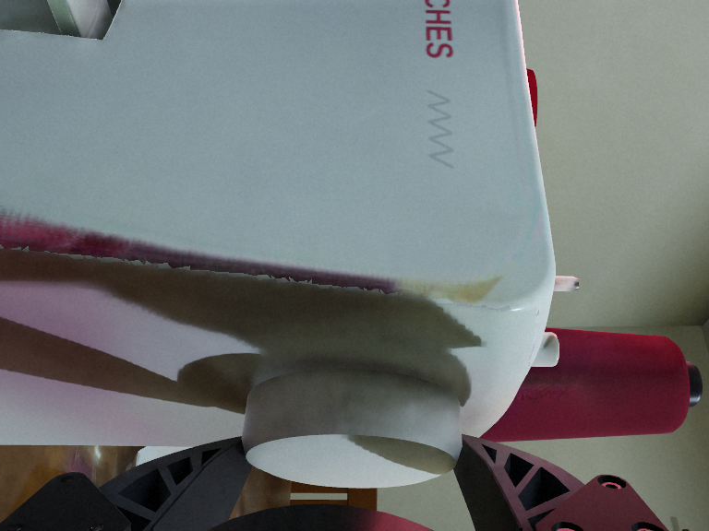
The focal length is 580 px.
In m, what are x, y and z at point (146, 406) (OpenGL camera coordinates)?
(-0.071, -0.048, -0.204)

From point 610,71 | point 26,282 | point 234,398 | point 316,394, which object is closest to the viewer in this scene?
point 26,282

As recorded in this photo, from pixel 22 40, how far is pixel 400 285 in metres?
0.115

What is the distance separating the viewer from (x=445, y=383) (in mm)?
164

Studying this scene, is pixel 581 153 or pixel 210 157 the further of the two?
pixel 581 153

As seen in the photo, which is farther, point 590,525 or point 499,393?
point 499,393

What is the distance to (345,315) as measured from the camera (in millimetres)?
133

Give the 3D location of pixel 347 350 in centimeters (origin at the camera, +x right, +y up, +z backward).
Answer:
(-0.2, -2.2, -15.0)

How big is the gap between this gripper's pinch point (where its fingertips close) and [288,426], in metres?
0.043

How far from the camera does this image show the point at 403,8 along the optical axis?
6.99 inches

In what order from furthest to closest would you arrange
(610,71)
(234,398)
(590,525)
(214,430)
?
(610,71) > (214,430) > (234,398) > (590,525)

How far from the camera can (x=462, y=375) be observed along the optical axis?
15.8cm

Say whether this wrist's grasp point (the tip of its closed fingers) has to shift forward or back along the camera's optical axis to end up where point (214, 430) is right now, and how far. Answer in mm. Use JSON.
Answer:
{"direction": "forward", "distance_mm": 36}

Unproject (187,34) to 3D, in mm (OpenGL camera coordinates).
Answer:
(-44, 62, -158)

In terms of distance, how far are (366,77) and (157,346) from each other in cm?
9.1

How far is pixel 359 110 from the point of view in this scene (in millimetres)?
150

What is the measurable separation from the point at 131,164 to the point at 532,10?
60.51 inches

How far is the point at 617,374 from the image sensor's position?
0.243m

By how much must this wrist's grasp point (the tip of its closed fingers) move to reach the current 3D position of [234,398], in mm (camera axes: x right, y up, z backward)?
(-38, 10, 0)

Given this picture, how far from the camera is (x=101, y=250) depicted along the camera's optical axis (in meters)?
0.121

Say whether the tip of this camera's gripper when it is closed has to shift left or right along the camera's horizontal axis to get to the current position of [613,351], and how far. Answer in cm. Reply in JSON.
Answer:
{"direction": "right", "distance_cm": 11.3}

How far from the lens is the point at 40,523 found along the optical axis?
0.379 ft

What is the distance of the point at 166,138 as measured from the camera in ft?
0.445

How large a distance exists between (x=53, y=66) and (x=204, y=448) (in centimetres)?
11.0

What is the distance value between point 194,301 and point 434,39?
0.336 feet

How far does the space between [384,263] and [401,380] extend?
0.044 metres

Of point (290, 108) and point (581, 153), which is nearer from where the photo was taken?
point (290, 108)
